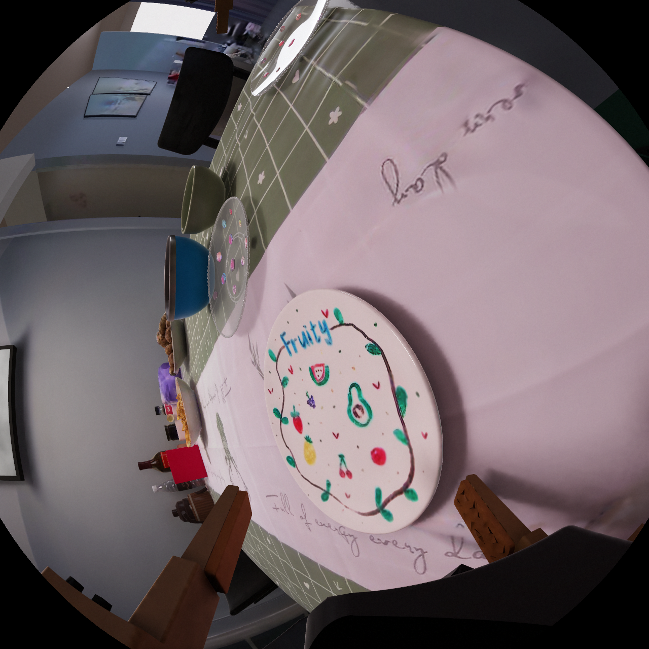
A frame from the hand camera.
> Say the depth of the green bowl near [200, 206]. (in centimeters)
25.6
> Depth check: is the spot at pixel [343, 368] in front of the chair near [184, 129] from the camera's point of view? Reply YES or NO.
YES
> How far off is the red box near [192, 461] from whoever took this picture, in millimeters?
682
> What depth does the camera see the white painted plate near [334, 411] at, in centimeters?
13.8
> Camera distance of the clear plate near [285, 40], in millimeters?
161
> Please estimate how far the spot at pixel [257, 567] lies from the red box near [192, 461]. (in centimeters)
39.0
